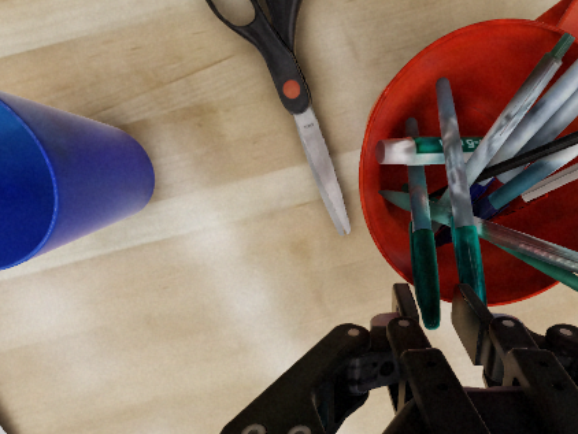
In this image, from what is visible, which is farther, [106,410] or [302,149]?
[106,410]

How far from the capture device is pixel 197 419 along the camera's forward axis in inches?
11.61

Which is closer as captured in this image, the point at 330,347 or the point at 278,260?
the point at 330,347

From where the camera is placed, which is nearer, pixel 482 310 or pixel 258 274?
pixel 482 310

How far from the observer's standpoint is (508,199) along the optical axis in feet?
0.575

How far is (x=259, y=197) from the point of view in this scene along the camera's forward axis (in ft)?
0.843

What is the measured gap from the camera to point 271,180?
0.254 meters

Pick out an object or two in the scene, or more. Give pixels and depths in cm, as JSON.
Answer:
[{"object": "green pen", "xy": [560, 273], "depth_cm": 14.4}, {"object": "black pen", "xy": [507, 166], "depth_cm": 16.6}]

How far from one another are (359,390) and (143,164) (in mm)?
203

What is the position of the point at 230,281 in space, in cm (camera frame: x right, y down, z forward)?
(-3.8, 5.2, 27.1)

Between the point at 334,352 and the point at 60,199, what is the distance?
14.0cm

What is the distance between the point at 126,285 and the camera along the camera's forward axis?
28.5cm

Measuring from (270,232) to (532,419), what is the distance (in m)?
0.208

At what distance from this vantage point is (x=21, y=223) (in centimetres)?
23.5

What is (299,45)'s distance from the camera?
0.238m

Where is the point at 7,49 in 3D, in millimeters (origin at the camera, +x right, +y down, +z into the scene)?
(-162, -97, 271)

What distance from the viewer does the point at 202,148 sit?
0.850 feet

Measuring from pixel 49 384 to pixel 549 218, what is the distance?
0.393 meters
